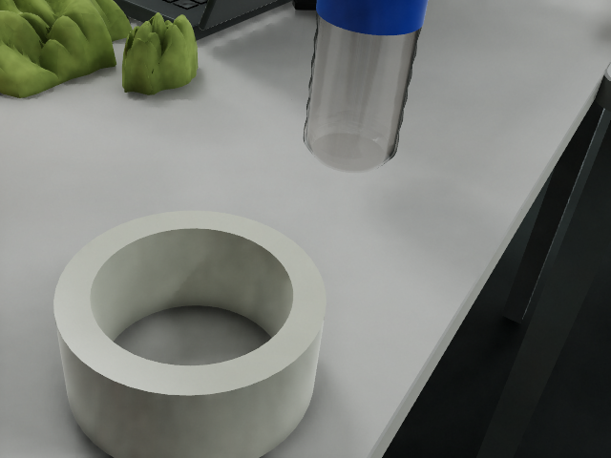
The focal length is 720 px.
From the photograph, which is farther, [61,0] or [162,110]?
[61,0]

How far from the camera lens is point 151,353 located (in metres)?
0.316

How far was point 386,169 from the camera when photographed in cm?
45.4

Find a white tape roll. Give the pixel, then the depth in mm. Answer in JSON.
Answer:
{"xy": [170, 269], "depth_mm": 323}

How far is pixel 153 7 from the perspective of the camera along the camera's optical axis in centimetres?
58.9

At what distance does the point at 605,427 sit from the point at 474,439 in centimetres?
24.4

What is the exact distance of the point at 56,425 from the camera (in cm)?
28.2

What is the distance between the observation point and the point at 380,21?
0.379 meters

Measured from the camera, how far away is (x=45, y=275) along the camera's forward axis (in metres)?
0.348

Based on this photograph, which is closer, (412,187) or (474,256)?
(474,256)

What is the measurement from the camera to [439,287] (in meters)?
0.369

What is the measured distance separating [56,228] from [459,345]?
3.671 feet

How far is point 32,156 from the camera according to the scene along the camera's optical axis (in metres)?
0.427

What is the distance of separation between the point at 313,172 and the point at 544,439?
3.174 feet

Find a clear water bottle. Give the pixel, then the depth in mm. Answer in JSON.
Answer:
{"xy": [358, 110], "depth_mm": 412}

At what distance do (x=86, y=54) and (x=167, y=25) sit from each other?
61 millimetres

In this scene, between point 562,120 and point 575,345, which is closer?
point 562,120

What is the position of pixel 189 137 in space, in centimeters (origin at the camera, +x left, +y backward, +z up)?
(7.4, -46.1, 5.8)

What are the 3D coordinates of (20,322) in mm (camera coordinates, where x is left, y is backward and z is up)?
(127, -323, -42)
